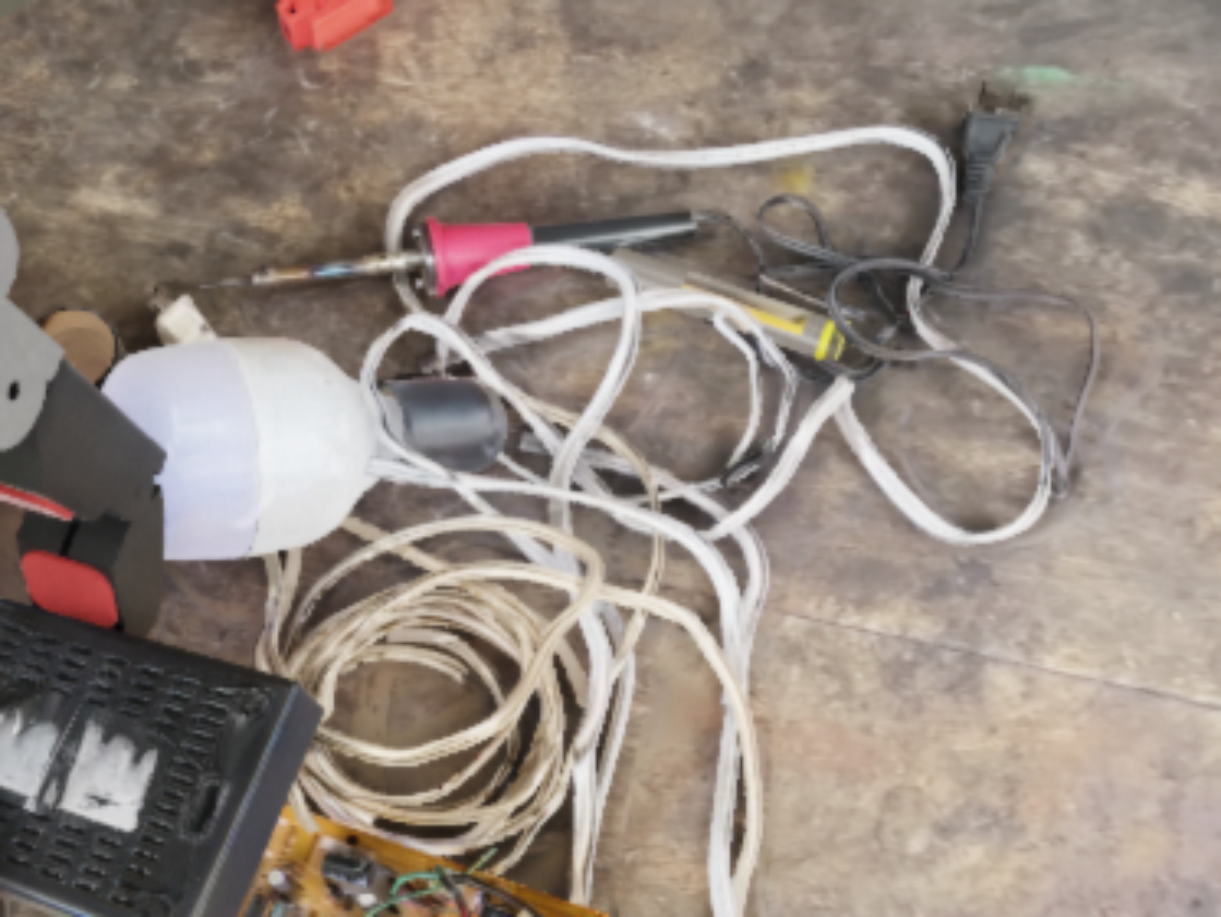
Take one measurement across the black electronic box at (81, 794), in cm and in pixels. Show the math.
Actual size ≈ 9.5 cm
Opposite edges: (39, 909), (140, 637)
Size in pixels = √((140 − 39)² + (909 − 637)²) = 290 px
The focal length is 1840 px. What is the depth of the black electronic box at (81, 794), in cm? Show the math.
Distance = focal length × actual size ÷ size in pixels = 1840 × 9.5 ÷ 290 = 60.3 cm
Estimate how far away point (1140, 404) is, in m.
0.74
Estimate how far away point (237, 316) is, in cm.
78.5
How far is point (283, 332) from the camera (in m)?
0.78
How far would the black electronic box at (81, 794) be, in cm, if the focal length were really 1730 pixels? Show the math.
Distance = focal length × actual size ÷ size in pixels = 1730 × 9.5 ÷ 290 = 56.7 cm
